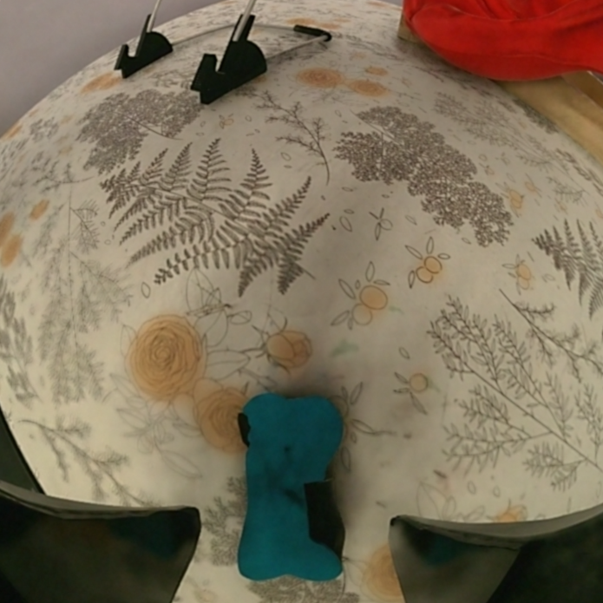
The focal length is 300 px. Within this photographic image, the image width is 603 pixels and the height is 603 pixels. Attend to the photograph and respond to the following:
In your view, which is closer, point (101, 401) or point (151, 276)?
point (101, 401)

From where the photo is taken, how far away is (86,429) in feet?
0.37

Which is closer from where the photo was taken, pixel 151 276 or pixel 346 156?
pixel 151 276

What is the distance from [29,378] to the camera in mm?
119

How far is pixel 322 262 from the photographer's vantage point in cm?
14.0

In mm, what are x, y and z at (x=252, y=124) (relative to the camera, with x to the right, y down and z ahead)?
(-34, -120, 178)

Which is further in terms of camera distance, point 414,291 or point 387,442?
point 414,291

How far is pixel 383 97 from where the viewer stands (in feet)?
0.63

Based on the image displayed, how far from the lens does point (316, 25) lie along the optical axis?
258mm

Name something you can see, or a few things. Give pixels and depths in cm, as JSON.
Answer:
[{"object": "whiteboard stand", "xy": [244, 65], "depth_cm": 18.2}, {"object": "blue whiteboard eraser", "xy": [278, 468], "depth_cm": 8.9}]

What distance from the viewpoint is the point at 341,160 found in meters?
0.16

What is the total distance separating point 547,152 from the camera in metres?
0.18

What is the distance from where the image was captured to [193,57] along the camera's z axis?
0.23m

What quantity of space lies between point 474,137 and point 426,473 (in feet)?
0.74

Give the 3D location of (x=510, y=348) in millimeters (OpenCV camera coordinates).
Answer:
(104, 23, 123)

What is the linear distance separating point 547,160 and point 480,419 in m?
0.23

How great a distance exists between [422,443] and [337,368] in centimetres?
5.0

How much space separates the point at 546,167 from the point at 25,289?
1.303ft
